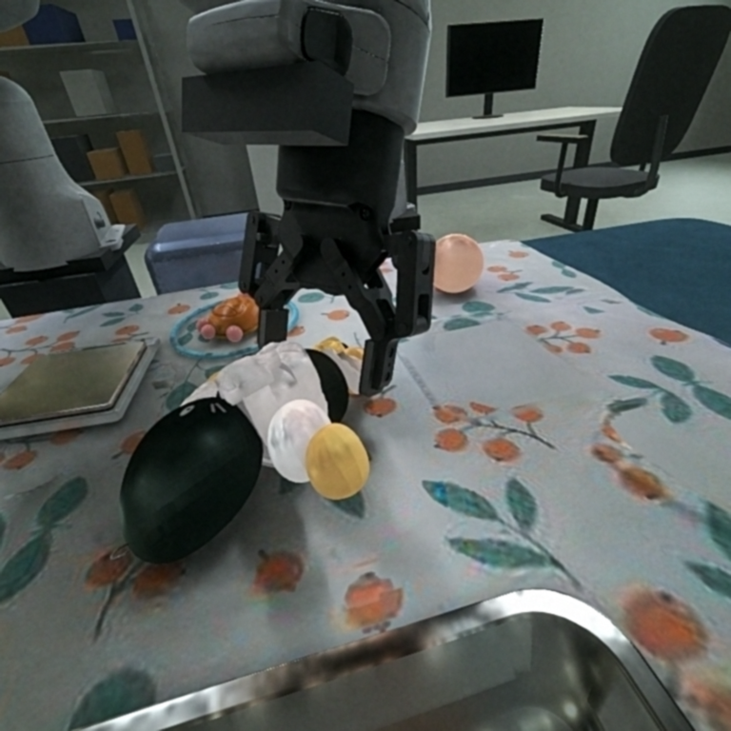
[request] Quick one: depth of the black white plush toy at pixel (307, 387)? Measure in centimeters. Format: JSON
[reply] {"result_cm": 24.3}
[request] How far is the black white plush toy at pixel (307, 387) located from the blue ring at pixel (227, 355)? Measure in centimeters. Format: JSON
[reply] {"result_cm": 17.1}
[request] Let me know how far beyond the spot at pixel (248, 39) the blue ring at pixel (227, 355) sits along the viewing direction. Measure in centimeters. Format: JSON
[reply] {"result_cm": 21.3}
